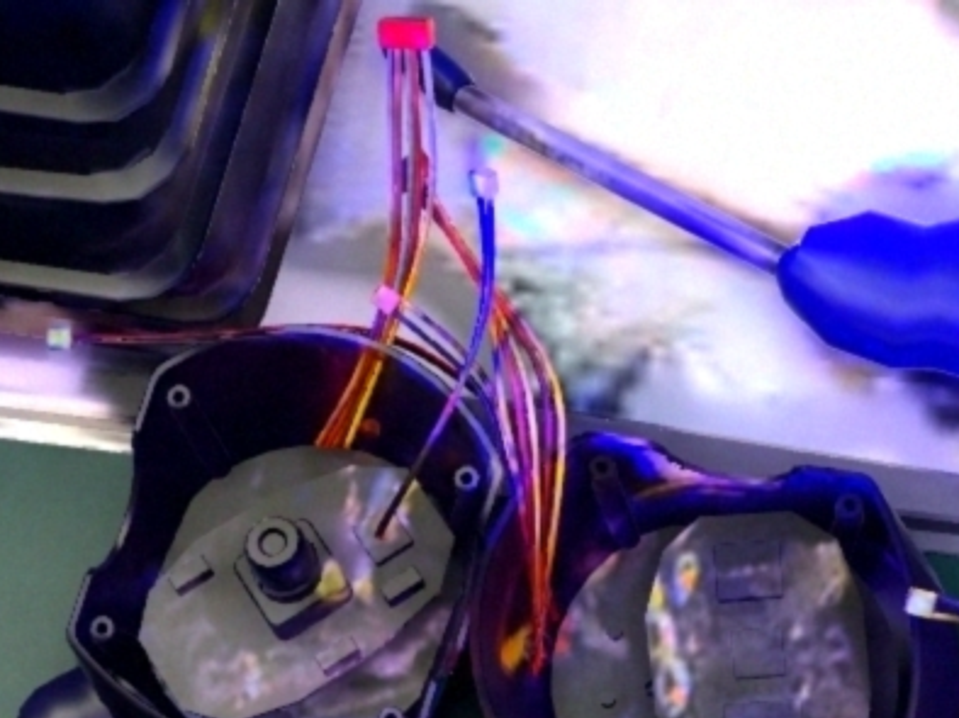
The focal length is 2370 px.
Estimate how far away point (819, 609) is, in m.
0.457
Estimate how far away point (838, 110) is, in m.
0.525
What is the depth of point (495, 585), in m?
0.453
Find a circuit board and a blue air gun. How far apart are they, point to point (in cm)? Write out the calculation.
Circuit board: pixel (770, 675), depth: about 45.2 cm
Blue air gun: pixel (931, 293), depth: about 47.9 cm
Offset in the image plane: about 8.3 cm
Depth offset = 47.9 - 45.2 = 2.7 cm
Straight-line distance = sqrt(offset in the image plane^2 + depth offset^2) = sqrt(8.3^2 + 2.7^2) = 8.7 cm
